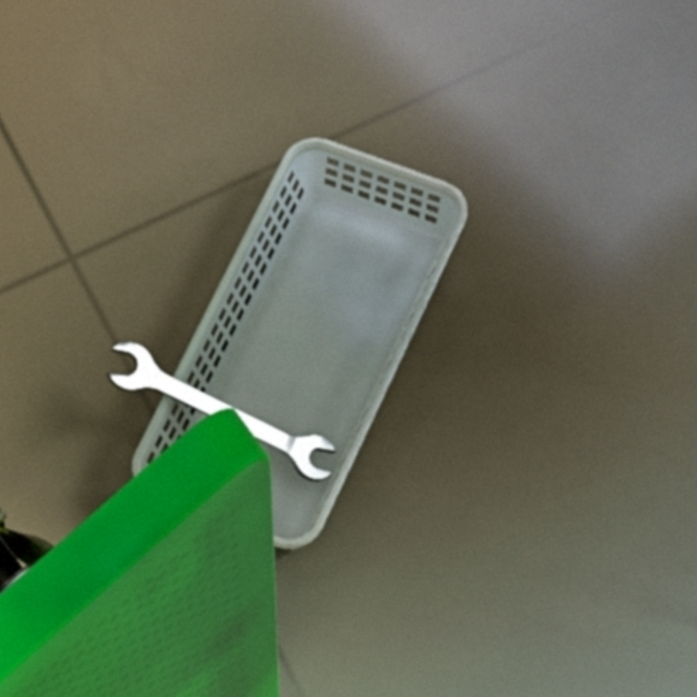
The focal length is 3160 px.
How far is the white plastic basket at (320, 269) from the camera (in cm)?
208.5
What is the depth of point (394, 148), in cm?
214.9
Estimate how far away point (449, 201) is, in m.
2.079
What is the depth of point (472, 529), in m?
2.007
